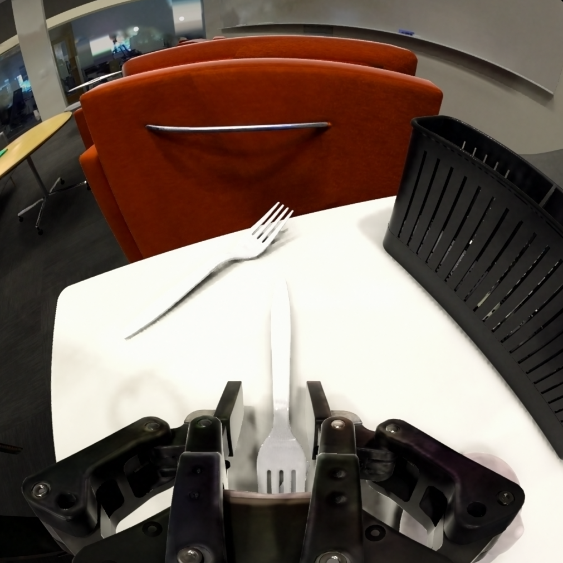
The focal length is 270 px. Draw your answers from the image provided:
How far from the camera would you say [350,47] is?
1.213 ft

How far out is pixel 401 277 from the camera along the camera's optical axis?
0.663 ft

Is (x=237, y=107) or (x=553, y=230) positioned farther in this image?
(x=237, y=107)

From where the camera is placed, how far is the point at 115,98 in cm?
37.8

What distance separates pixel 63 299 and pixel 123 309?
2.86 inches

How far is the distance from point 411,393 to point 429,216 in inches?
4.48

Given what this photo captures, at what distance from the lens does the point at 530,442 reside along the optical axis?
0.111 m

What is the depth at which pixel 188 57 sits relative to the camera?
0.407 meters

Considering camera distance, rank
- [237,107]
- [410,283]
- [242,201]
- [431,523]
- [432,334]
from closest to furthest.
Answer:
[431,523], [432,334], [410,283], [237,107], [242,201]

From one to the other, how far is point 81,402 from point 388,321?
219mm

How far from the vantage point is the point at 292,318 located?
0.181 metres

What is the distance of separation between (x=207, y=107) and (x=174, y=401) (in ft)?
1.477

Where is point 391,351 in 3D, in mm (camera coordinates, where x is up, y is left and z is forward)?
(-45, -72, 165)

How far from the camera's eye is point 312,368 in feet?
0.522

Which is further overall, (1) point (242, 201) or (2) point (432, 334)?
(1) point (242, 201)

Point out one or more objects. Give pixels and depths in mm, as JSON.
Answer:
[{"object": "black cutlery box", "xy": [507, 250], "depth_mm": 116}, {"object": "fork", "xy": [273, 455], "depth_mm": 124}]

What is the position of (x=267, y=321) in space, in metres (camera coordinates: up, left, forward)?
(-0.026, 0.010, 0.180)

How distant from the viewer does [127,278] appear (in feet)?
0.665
